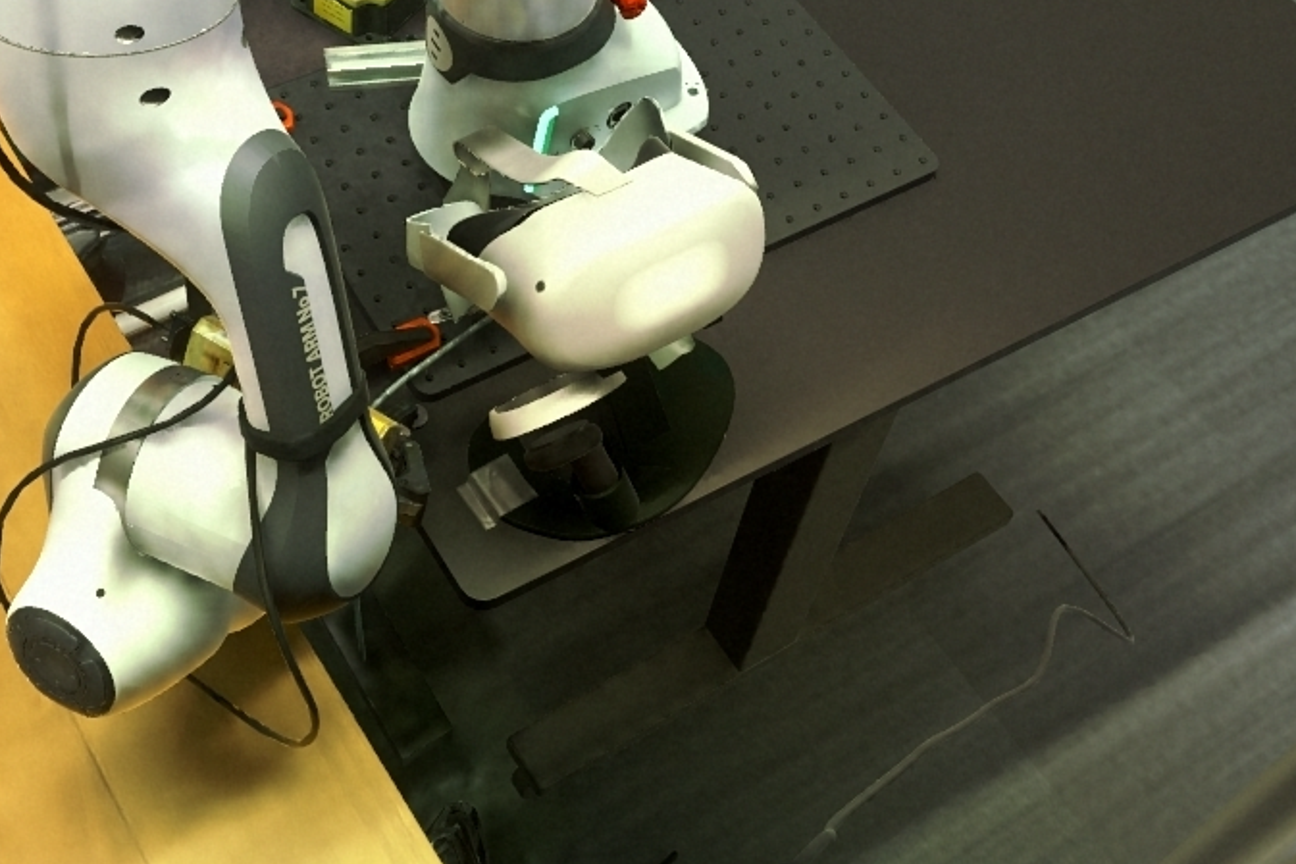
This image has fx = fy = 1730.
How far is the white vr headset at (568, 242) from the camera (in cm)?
106.2
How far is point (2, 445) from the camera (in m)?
1.124
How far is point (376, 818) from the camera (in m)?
1.005
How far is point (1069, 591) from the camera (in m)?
2.109
